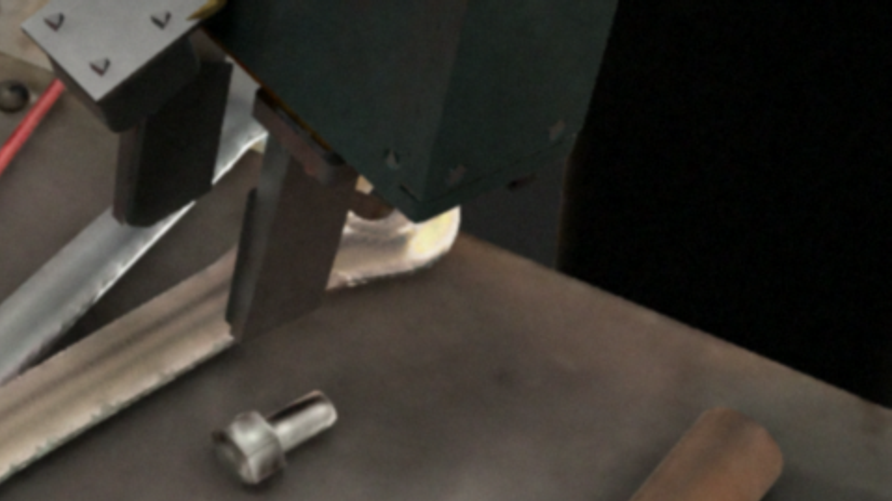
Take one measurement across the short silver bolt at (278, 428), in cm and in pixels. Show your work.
Physical size: about 2.9 cm
Edges: (221, 465), (328, 398)
Size in pixels = sqrt((328 - 221)^2 + (465 - 398)^2) = 126 px
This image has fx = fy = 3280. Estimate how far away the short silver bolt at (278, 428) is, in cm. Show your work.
Depth = focal length * physical size / size in pixels = 3280 * 2.9 / 126 = 75.5 cm
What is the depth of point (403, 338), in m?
0.774
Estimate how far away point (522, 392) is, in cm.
76.3
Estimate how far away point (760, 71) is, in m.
1.085
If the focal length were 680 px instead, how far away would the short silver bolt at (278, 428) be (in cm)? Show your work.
Depth = focal length * physical size / size in pixels = 680 * 2.9 / 126 = 15.7 cm
